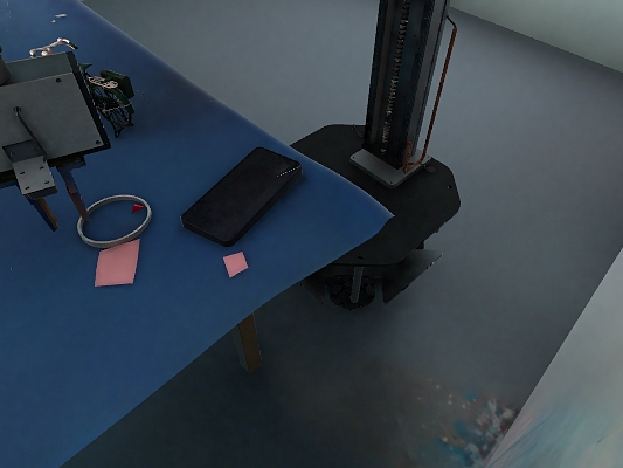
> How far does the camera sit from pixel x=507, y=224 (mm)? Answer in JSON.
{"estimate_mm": 1593}
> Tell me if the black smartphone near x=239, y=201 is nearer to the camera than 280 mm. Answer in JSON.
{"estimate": false}
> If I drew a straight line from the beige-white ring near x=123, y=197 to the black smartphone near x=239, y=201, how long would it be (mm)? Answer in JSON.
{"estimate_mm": 150}
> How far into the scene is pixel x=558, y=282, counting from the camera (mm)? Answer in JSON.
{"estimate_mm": 1419}
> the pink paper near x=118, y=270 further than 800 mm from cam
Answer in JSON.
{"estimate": false}
